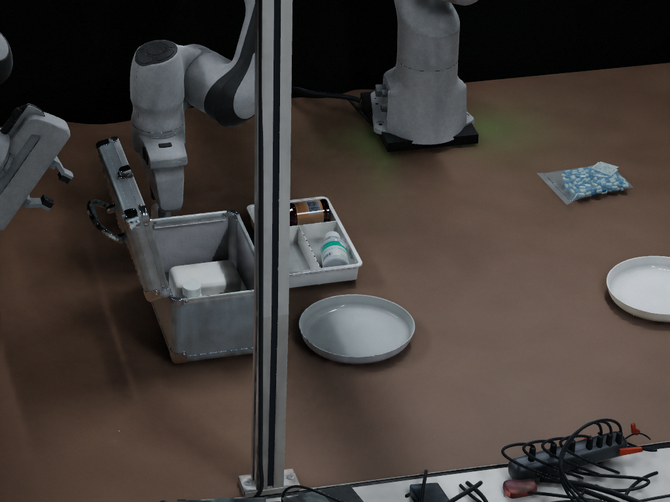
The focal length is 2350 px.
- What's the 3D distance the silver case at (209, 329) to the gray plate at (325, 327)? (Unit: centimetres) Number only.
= 21
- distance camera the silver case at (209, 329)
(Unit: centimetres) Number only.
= 362
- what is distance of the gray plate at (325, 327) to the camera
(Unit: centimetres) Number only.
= 373
